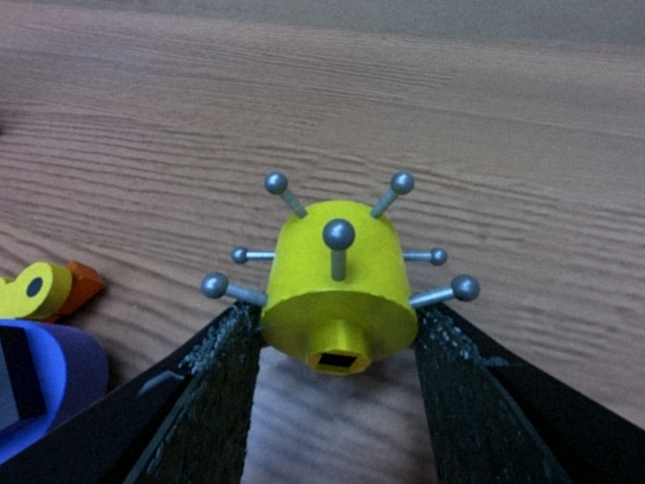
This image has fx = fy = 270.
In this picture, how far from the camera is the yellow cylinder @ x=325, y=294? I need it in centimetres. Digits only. 6.6
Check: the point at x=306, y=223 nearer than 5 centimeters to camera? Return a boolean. False
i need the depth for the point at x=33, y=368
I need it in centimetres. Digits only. 9.0
